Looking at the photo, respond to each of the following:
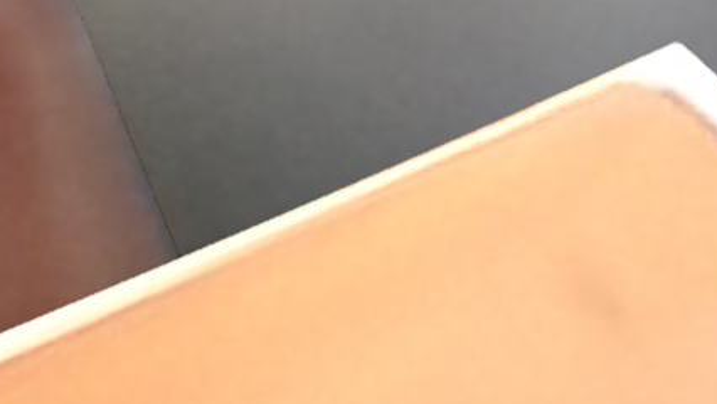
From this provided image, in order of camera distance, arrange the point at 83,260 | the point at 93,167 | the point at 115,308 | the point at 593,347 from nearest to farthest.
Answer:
1. the point at 593,347
2. the point at 115,308
3. the point at 83,260
4. the point at 93,167

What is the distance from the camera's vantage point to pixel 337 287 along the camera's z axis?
0.400 ft

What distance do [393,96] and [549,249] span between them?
141 mm

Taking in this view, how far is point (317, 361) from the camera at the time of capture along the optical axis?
0.113m

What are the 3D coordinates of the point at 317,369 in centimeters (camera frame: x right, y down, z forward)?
(-0.5, 2.3, 11.2)

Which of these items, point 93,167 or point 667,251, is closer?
point 667,251

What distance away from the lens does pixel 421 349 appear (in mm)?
111

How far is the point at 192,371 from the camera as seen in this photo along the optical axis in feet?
0.379

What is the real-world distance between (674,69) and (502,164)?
1.59 inches

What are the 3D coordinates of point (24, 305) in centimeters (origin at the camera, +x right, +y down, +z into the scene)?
(-8.9, 2.8, 23.1)

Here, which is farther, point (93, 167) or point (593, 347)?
point (93, 167)

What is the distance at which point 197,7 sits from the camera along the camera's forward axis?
0.319m

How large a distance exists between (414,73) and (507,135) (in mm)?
120

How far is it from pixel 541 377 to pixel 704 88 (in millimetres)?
69

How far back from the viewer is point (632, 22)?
25.2cm

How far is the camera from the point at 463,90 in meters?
0.249

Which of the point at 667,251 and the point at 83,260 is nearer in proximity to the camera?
the point at 667,251

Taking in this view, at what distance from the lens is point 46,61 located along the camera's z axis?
0.317 meters

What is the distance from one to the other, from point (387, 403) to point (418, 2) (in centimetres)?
20.6

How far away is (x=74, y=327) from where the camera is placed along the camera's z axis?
0.129 m

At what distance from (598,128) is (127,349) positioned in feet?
0.275

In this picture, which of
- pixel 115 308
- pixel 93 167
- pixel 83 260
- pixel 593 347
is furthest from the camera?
pixel 93 167

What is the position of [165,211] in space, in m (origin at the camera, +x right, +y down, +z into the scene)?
(-0.055, 0.003, 0.242)
